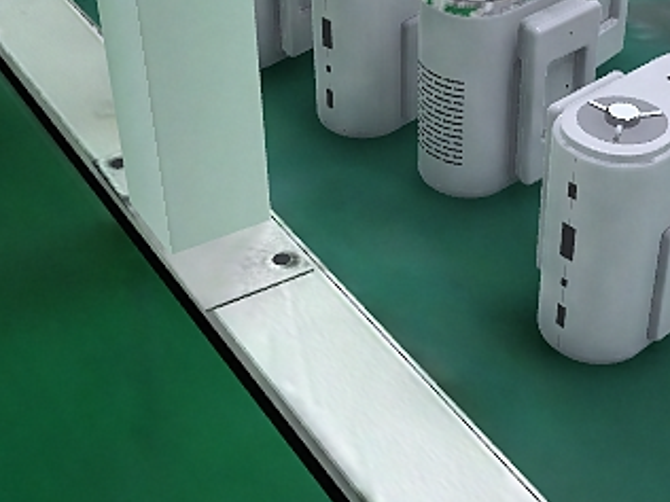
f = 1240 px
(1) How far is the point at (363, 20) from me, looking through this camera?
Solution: about 17.7 in
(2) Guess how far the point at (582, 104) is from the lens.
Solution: about 13.8 in
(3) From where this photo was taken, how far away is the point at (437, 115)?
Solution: about 17.0 in
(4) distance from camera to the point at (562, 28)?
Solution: about 16.1 in
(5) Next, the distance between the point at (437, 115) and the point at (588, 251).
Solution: about 4.0 in
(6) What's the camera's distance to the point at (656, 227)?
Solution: about 13.7 in
